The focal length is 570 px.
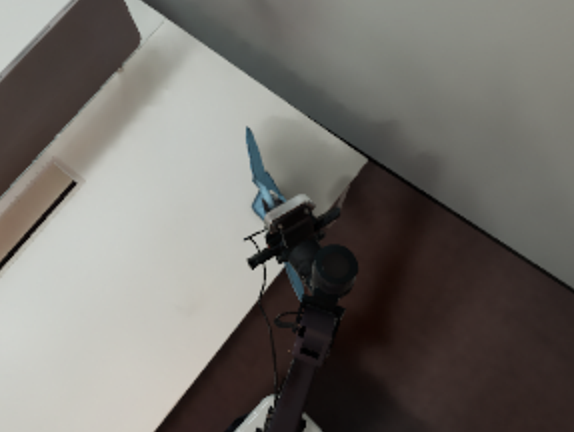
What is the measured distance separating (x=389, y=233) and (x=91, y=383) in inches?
49.17

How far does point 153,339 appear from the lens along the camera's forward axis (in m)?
1.371

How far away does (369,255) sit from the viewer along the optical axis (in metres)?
2.181

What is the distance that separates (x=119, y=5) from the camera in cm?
132.4

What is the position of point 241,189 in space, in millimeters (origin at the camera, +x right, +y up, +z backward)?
(-120, 71, -1454)

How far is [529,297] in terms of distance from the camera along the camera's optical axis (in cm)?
215.0

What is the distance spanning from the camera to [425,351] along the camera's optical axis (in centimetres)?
210.7

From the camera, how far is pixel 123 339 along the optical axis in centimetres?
137.1

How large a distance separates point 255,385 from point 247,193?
0.911 metres

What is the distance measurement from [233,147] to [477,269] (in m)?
1.144

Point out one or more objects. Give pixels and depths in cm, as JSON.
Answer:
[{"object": "sleeveless shirt", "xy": [259, 209], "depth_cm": 142.8}]

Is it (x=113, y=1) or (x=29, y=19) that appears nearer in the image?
(x=113, y=1)

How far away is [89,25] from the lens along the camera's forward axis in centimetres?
127.7

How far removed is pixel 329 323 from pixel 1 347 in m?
0.947

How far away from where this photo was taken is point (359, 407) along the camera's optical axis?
2.065m

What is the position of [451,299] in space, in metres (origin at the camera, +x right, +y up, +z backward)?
(0.587, -0.295, -2.147)

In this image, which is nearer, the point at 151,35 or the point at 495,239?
the point at 151,35

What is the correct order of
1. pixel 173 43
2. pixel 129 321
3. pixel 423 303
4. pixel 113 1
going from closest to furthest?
pixel 113 1, pixel 129 321, pixel 173 43, pixel 423 303
